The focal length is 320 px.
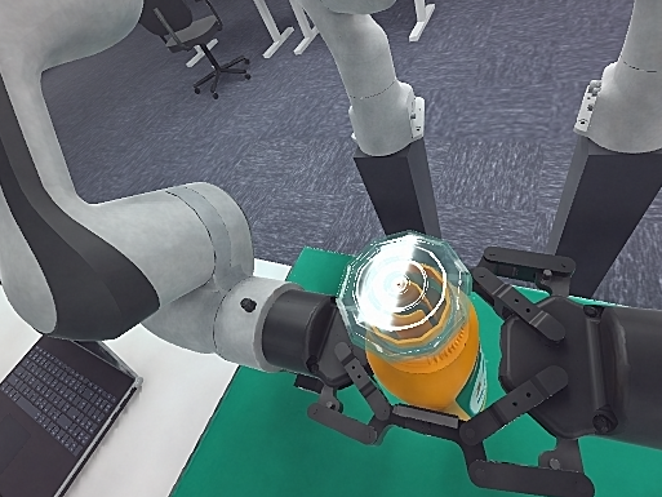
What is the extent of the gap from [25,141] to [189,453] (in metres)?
0.53

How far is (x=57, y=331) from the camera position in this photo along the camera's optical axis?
243mm

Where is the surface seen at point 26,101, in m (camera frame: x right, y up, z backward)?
(-0.186, 0.093, -0.237)

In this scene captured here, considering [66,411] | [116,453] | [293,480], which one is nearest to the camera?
[293,480]

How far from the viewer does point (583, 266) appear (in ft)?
2.60

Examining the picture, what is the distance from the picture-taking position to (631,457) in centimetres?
32.6

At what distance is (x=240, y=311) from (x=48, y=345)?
791 mm

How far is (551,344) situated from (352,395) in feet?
1.27

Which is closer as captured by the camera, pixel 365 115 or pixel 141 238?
pixel 141 238

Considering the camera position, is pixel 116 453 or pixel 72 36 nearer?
pixel 72 36

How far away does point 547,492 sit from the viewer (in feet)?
0.47

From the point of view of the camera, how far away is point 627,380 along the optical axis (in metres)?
0.13

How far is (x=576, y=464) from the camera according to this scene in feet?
0.49

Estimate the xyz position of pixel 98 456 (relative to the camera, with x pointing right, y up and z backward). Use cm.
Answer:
(-39.8, -37.1, -64.2)

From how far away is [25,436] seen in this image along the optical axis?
0.71 m

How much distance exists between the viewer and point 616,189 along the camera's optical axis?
1.857 ft

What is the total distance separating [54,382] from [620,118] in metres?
1.21

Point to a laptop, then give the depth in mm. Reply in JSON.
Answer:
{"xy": [35, 449], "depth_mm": 683}
